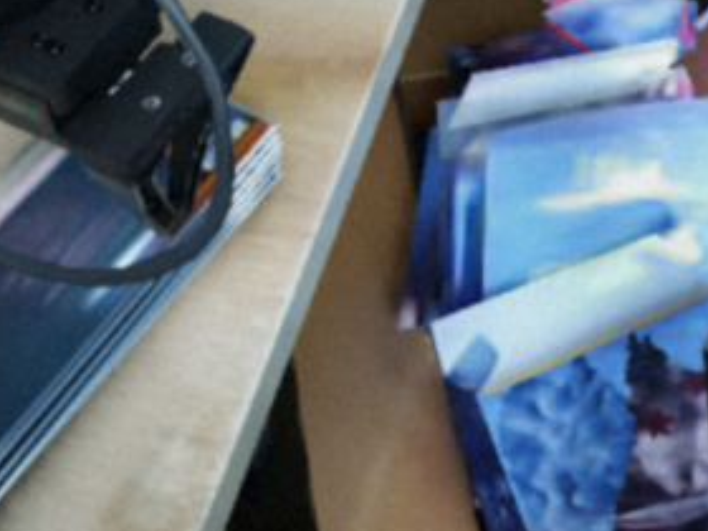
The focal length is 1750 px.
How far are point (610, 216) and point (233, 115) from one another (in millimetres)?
283

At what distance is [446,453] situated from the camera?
894mm

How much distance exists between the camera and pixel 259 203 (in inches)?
26.38

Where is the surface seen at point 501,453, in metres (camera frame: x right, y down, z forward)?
(0.073, 0.093, 0.869)

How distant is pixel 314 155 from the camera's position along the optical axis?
0.682 m

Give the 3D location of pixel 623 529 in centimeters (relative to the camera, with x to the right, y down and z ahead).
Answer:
(13.3, 13.1, 86.8)

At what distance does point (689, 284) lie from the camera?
33.46 inches

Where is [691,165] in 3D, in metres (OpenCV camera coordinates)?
(0.168, -0.050, 0.876)

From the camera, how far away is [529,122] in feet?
3.011

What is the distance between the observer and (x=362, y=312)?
93.0 centimetres

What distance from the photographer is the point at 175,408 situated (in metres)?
0.618

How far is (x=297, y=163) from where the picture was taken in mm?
681

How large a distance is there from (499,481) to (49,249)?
347 mm

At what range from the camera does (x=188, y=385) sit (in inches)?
24.52

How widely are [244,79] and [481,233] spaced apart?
235 millimetres

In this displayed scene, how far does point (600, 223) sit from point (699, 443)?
0.390 ft
